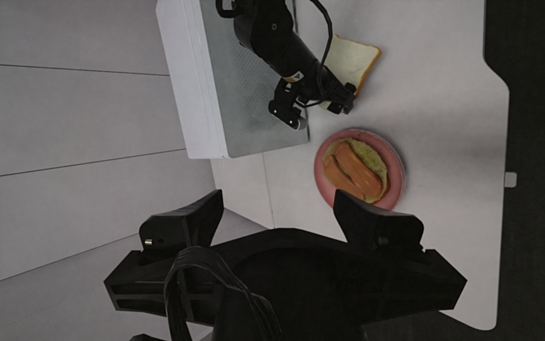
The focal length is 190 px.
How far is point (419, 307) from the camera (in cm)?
9.4
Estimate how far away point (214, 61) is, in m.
0.363
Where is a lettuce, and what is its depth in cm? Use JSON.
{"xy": [369, 158], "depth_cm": 39.4}
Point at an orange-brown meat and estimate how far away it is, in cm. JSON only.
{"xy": [362, 180], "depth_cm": 40.8}
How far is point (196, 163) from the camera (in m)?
1.197
